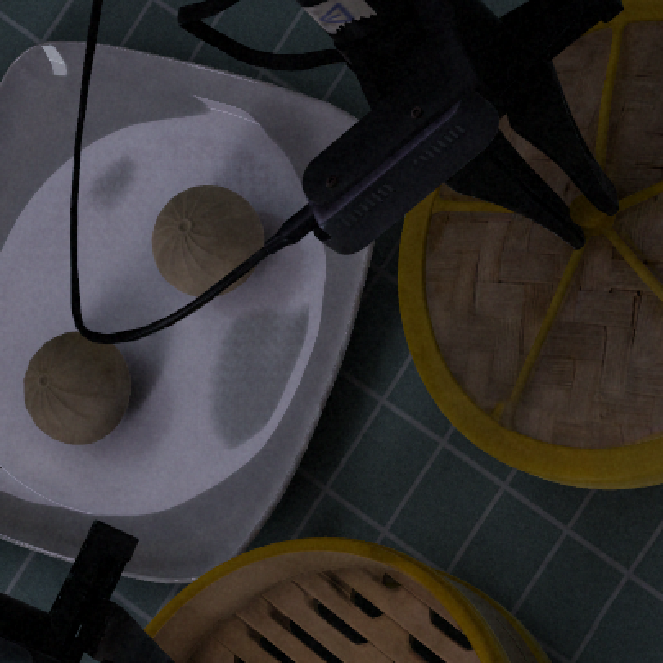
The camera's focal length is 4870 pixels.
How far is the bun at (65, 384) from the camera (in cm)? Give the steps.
Real size ≈ 5.0 cm
Edge pixels: (26, 370), (125, 408)
Size in the image = √((125 − 26)² + (408 − 370)²) = 106 px
Distance = focal length × real size / size in the image = 4870 × 5.0 / 106 = 229.7 cm
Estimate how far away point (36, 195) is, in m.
2.30
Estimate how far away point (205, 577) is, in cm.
212.8
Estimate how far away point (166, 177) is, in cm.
227.2
